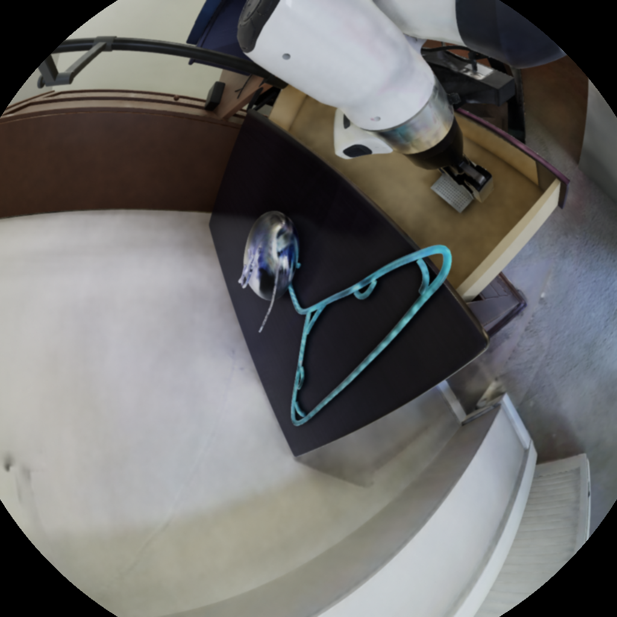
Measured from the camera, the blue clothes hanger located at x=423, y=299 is ten inches away.
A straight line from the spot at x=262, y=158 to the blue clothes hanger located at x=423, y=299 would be twenty inches long.
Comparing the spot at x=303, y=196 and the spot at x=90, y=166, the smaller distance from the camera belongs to the spot at x=303, y=196.
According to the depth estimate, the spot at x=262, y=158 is twenty-one inches from the camera.
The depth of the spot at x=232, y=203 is twenty-seven inches.
